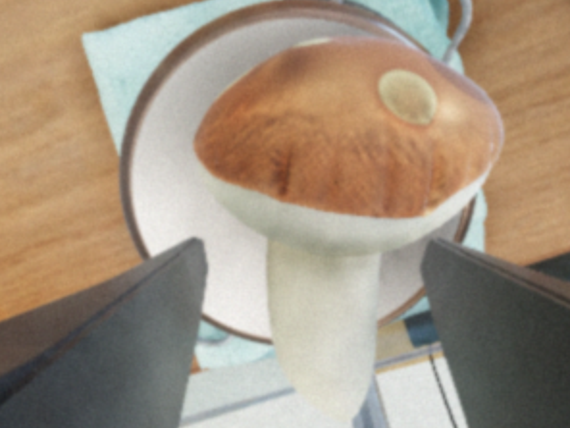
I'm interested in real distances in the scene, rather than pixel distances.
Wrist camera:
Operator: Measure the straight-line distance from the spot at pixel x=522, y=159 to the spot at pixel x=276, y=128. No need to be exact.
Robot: About 11 cm.
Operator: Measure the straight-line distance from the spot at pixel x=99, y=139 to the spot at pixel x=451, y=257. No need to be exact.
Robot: About 11 cm.
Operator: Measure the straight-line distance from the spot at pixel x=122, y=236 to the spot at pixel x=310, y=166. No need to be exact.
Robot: About 11 cm.
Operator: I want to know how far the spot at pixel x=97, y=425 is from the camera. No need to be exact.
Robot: About 5 cm.
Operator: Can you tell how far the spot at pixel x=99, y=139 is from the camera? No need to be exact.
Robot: About 14 cm.
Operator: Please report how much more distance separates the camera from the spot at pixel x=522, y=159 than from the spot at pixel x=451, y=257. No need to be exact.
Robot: About 6 cm.
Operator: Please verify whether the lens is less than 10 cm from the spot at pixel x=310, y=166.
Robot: Yes.
